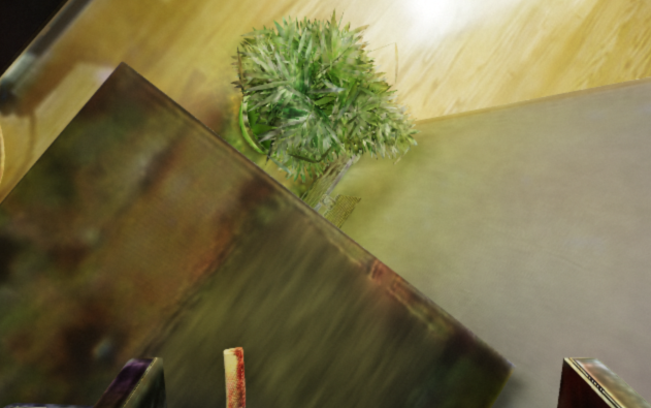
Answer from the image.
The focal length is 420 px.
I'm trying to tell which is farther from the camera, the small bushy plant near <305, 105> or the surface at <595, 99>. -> As for the small bushy plant near <305, 105> and the surface at <595, 99>, the farther away is the small bushy plant near <305, 105>.
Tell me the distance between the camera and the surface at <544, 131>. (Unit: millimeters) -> The distance between the lens and the surface at <544, 131> is 482 millimetres.
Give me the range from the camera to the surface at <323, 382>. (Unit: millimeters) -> In this image, the depth of the surface at <323, 382> is roughly 274 millimetres.
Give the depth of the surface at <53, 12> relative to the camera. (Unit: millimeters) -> The picture puts the surface at <53, 12> at a depth of 785 millimetres.
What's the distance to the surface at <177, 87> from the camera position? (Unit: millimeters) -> The camera is separated from the surface at <177, 87> by 928 millimetres.
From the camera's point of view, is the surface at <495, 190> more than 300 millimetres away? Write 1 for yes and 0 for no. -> 1
